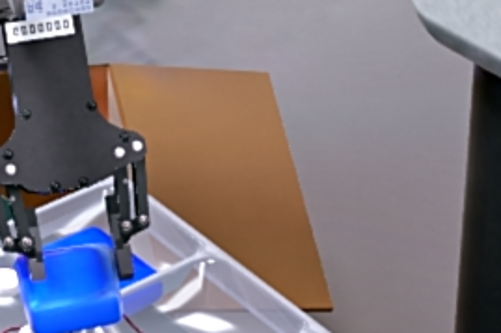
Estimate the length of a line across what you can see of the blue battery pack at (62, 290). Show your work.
Physical size ≈ 5.4 cm
Edges: (20, 299), (119, 279)
Size in pixels = sqrt((119 - 20)^2 + (299 - 279)^2) = 101 px
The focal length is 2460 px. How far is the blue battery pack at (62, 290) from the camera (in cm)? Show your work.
Depth = focal length * physical size / size in pixels = 2460 * 5.4 / 101 = 131.5 cm
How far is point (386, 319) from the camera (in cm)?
264.4
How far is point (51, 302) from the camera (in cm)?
131.2
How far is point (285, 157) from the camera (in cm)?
226.7
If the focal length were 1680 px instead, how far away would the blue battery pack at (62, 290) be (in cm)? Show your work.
Depth = focal length * physical size / size in pixels = 1680 * 5.4 / 101 = 89.8 cm
